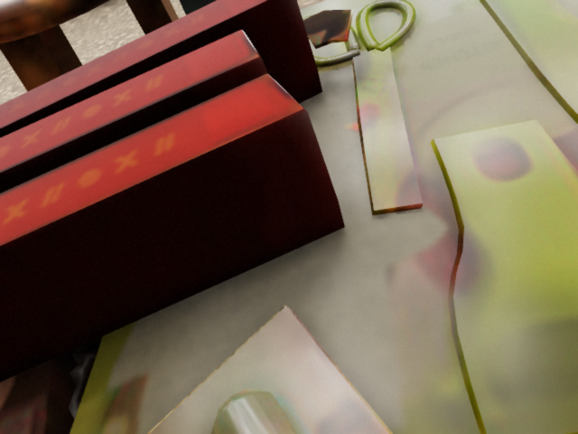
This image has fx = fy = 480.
[INFO] viewer distance to the spot at column 272, row 320: 147 mm
[INFO] d(the long red box located at column 219, row 163, the spot at column 394, row 263): 64 mm
[INFO] nearer the camera, the spot at column 202, row 260 or the spot at column 554, row 265: the spot at column 554, row 265
[INFO] d(the spot at column 272, row 320, the spot at column 202, row 260): 33 mm
